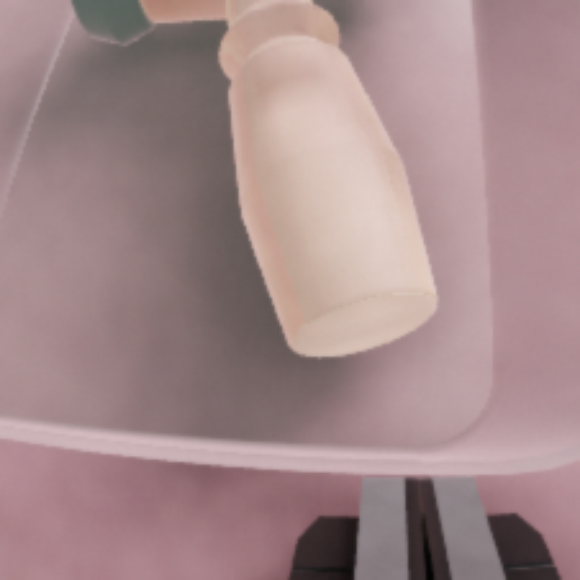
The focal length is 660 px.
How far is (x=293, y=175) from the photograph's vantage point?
81mm

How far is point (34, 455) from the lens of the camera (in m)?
0.098

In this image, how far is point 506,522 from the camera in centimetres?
7.1

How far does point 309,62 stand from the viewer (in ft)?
0.293

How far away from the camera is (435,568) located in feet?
0.189

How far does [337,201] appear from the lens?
79 millimetres

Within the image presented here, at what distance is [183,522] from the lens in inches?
3.63

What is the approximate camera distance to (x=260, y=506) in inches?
3.61

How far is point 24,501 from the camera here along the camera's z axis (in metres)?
0.096
